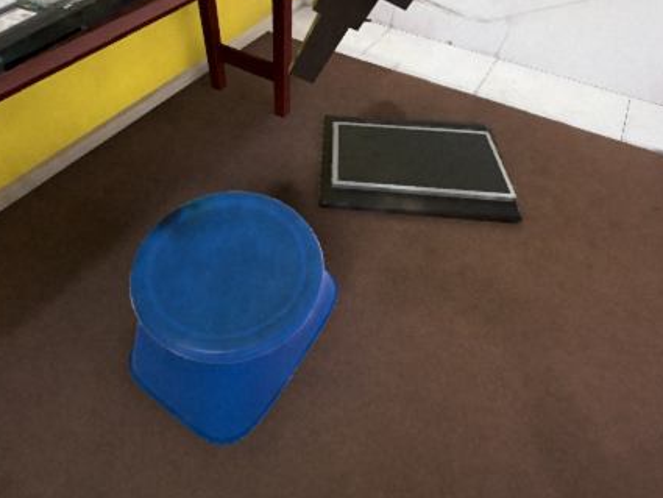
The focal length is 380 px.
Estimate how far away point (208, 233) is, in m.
0.598
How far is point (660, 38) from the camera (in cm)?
107.7
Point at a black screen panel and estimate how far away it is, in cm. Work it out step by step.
Position in the image: (364, 152)
Opposite edges: (321, 162), (506, 174)
Apparent size = sqrt((506 - 321)^2 + (174 - 162)^2) = 185 px
Physical size: about 46.3 cm
Depth = focal length * physical size / apparent size = 380 * 46.3 / 185 = 95.1 cm
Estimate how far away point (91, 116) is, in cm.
103.9
